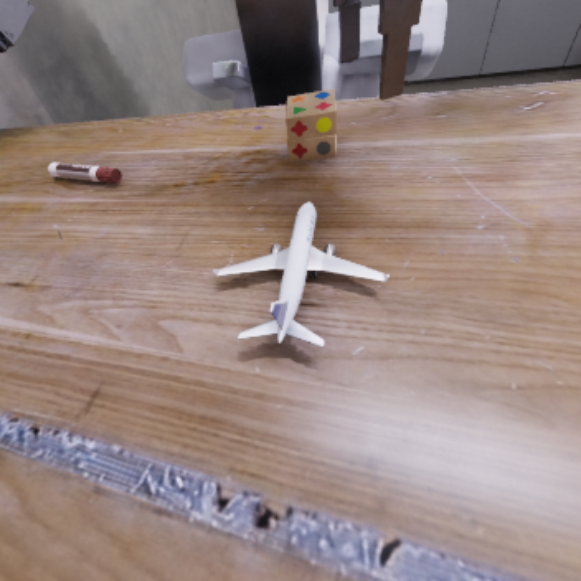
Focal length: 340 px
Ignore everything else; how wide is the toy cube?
roughly 0.048 meters
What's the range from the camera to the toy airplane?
roughly 0.254 meters
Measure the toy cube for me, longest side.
roughly 0.068 meters
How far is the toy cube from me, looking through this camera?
roughly 0.357 meters
